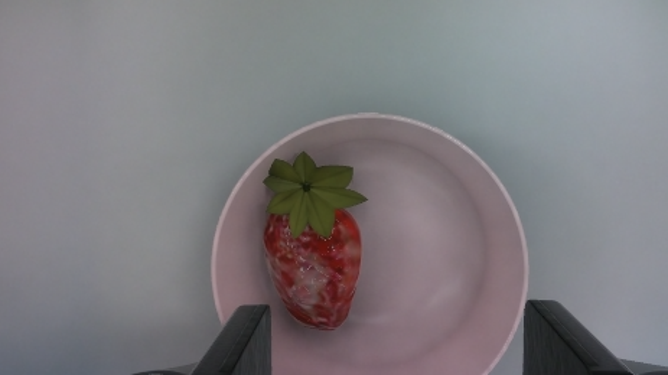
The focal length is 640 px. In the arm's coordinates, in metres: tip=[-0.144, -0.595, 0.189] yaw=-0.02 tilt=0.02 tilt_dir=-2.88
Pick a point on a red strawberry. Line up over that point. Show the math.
Red strawberry: at (321, 292)
Where the gripper would land: (387, 219)
Offset right in the picture ≈ -0.027 m
Offset up in the picture ≈ -0.026 m
Picture right, in the arm's axes = (cos(yaw), sin(yaw)) = (cos(-0.02), sin(-0.02)) = (1.000, -0.020)
Picture up, in the arm's axes = (-sin(yaw), cos(yaw)) = (0.020, 1.000)
Move = offset right · picture right + offset up · picture up = -0.027 · (1.000, -0.020) + (-0.026) · (0.020, 1.000) = (-0.028, -0.025) m
Goal = tip + move = (-0.144, -0.595) + (-0.028, -0.025) = (-0.172, -0.620) m
Distance to move = √((-0.028)² + (-0.025)²) = 0.038 m
Lined up to begin with (within 0.02 m)? 0.038 ≥ 0.02, so no
